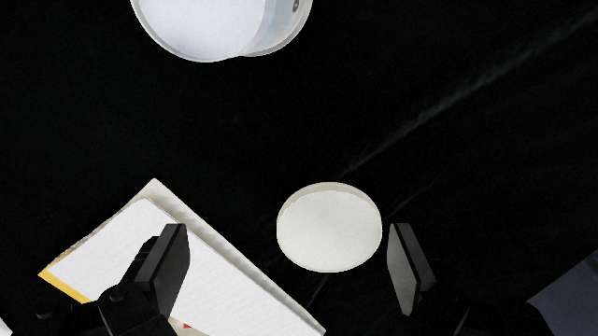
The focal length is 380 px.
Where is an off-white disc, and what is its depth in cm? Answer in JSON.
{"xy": [344, 216], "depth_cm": 27.1}
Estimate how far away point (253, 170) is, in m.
0.267
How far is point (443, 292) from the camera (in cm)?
11.4
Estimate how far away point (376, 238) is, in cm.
28.0
